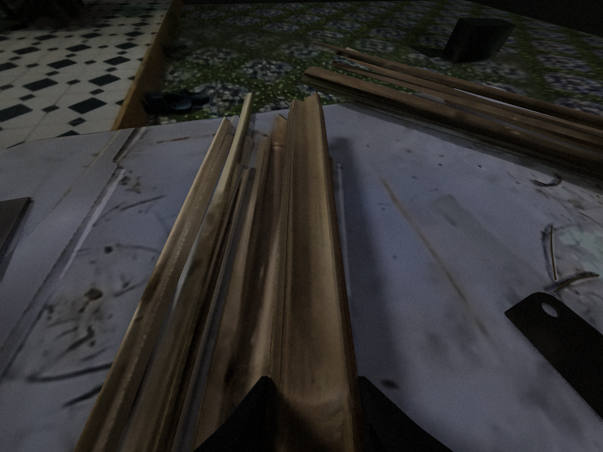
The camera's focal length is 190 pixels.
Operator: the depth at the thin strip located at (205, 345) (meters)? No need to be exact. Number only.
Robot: 0.11
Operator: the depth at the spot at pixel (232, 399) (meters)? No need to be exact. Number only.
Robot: 0.11
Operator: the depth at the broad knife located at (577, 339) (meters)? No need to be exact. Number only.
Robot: 0.13
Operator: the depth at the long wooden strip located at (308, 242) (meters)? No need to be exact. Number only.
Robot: 0.13
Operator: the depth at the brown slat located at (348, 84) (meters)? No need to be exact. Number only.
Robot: 0.31
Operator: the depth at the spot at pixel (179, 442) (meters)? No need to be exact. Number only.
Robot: 0.09
